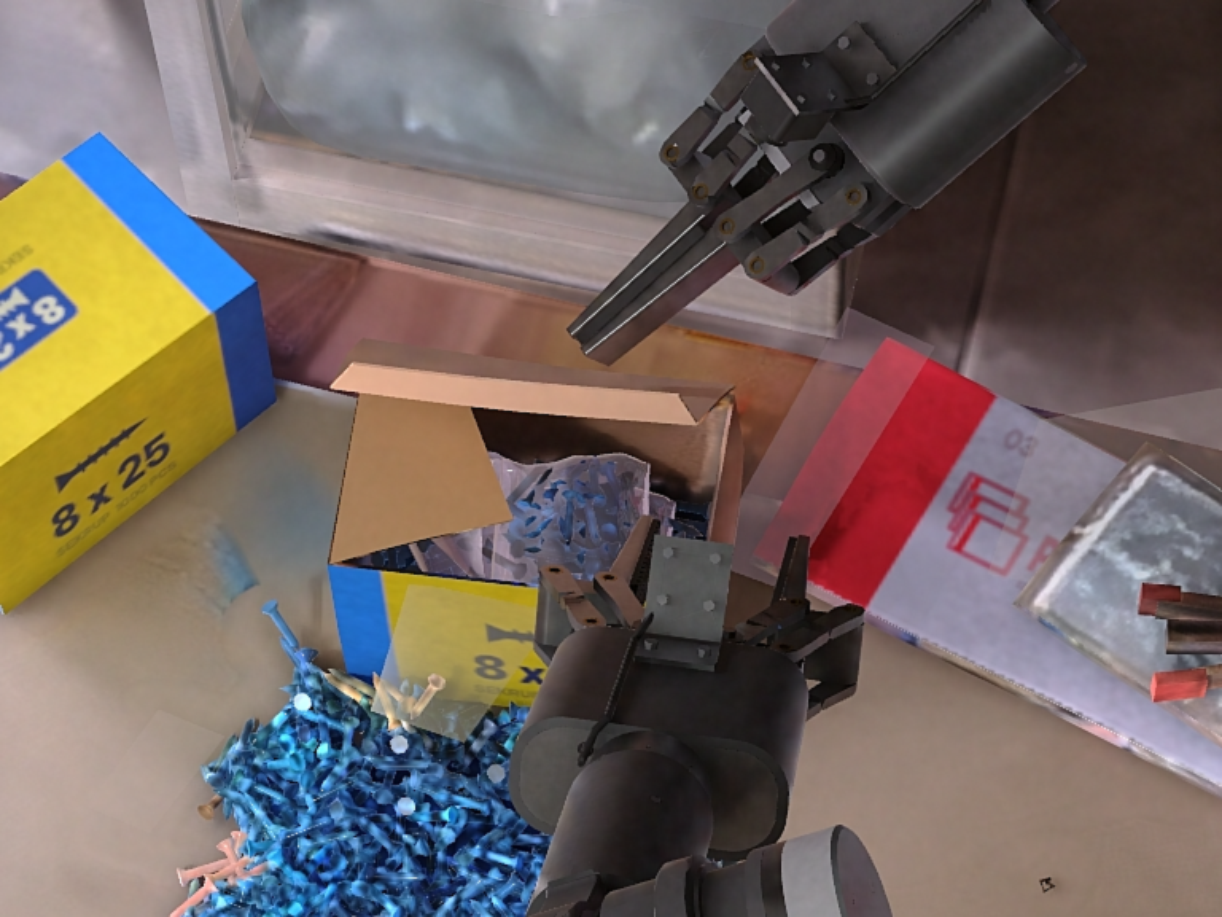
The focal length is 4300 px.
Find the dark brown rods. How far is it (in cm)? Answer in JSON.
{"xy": [1168, 604], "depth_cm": 166.7}
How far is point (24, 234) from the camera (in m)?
1.681
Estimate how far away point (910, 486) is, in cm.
172.4
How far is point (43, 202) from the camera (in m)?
1.688
